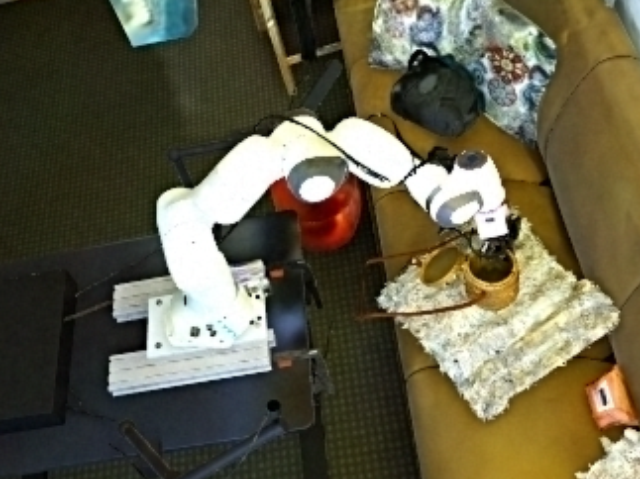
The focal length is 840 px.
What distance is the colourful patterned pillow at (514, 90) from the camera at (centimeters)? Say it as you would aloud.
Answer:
two hundred fifty-three centimetres
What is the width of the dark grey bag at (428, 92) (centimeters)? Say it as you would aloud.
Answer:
twenty-six centimetres
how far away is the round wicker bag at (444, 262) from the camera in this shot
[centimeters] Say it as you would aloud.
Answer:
two hundred fifteen centimetres
